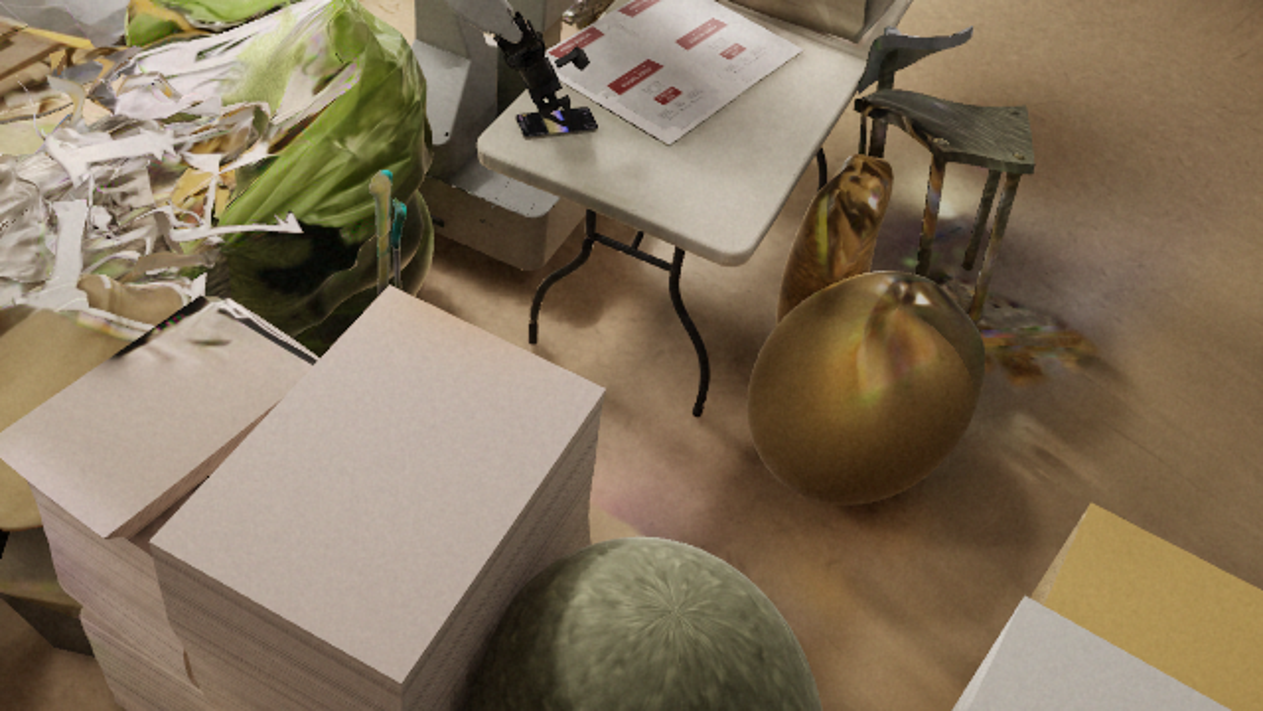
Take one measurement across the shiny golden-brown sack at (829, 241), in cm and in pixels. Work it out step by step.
Physical span ≈ 18.0 cm
Opposite edges: (797, 233), (873, 254)
Span in the image = √((873 - 797)² + (254 - 233)²) = 79 px
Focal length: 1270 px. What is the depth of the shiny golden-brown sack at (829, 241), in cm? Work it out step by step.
Distance from the camera = focal length × physical span / span in the image = 1270 × 18.0 / 79 = 289.4 cm
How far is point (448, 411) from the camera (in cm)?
185.5
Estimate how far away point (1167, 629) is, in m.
2.285
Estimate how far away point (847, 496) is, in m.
2.812
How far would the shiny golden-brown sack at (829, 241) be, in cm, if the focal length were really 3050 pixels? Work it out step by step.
Distance from the camera = focal length × physical span / span in the image = 3050 × 18.0 / 79 = 694.9 cm
